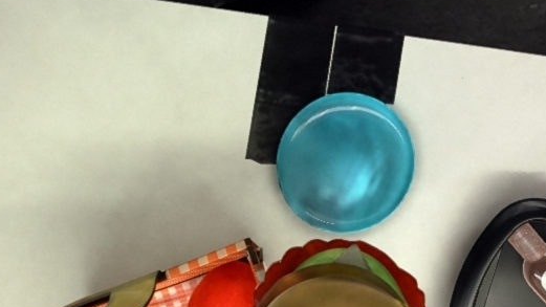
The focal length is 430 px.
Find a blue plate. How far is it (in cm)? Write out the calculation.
Location: (358, 178)
Edges: (345, 92), (345, 233)
Size in pixels = 233 - 92 = 141 px
Physical size ~ 10.2 cm
Distance = focal length * physical size / size in pixels = 430 * 10.2 / 141 = 31.1 cm
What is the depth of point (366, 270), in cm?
16.5
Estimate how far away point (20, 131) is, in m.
0.32
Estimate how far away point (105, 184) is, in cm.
31.7
